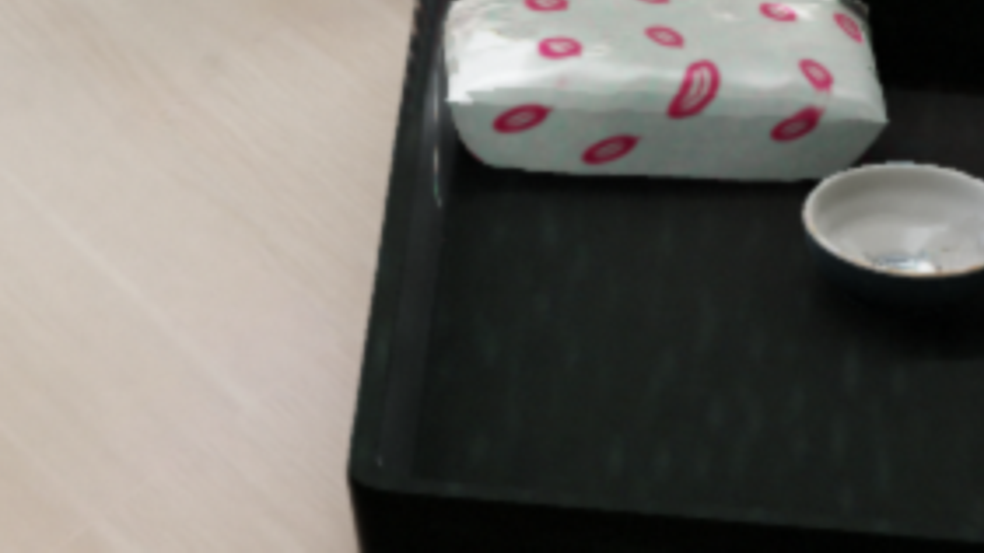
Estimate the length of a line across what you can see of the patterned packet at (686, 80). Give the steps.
Actual size ≈ 15.5 cm
Edges: (448, 73), (882, 87)
Apparent size = sqrt((882 - 448)^2 + (87 - 73)^2) = 434 px
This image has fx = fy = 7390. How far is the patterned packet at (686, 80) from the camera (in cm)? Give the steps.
Depth = focal length * actual size / apparent size = 7390 * 15.5 / 434 = 263.9 cm
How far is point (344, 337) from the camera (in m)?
2.529
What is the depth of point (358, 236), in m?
2.588
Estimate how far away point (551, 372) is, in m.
2.506
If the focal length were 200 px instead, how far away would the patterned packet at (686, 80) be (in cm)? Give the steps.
Depth = focal length * actual size / apparent size = 200 * 15.5 / 434 = 7.1 cm
